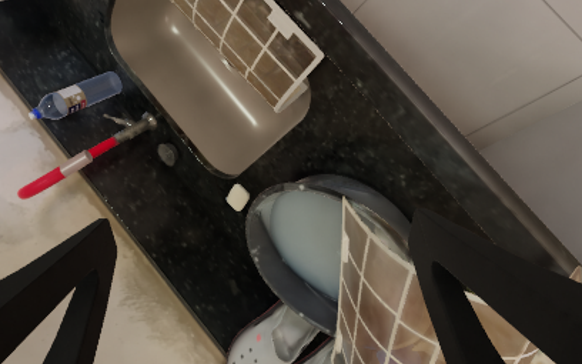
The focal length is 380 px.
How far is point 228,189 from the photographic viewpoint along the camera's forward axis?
34.81 inches

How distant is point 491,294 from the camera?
0.283ft

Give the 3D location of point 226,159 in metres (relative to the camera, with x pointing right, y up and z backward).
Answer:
(-0.164, 0.058, -0.929)

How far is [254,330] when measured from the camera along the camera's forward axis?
850 mm

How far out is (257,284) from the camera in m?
0.98

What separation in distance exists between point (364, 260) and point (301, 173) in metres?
0.24

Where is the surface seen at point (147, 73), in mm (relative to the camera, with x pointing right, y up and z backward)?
(-361, 271, -899)

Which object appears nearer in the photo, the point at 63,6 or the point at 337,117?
the point at 337,117

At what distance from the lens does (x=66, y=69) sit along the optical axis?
889 millimetres

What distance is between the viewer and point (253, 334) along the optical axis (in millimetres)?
845

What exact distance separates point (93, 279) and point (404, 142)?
0.55m

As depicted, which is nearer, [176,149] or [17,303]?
[17,303]

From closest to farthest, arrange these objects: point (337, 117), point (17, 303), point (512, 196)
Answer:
point (17, 303), point (512, 196), point (337, 117)

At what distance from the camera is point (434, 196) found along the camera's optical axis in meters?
0.62

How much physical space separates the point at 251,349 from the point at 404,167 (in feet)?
1.63

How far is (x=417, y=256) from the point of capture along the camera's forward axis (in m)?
0.12

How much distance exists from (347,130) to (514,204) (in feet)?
0.79
